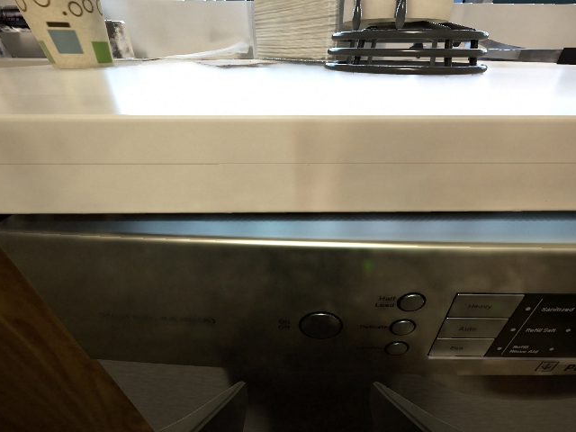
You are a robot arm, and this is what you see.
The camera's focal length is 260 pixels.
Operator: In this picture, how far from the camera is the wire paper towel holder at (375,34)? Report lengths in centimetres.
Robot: Around 21.7 centimeters
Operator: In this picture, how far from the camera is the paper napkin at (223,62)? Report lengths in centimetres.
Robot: Around 37.9 centimeters
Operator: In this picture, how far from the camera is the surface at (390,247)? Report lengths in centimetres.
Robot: Around 10.0 centimeters
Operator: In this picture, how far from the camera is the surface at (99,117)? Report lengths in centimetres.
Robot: Around 8.8 centimeters
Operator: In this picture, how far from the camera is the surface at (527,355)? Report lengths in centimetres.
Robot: Around 13.1 centimeters
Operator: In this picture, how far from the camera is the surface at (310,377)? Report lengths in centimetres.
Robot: Around 16.1 centimeters
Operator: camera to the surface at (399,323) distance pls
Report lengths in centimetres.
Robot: Around 12.2 centimeters
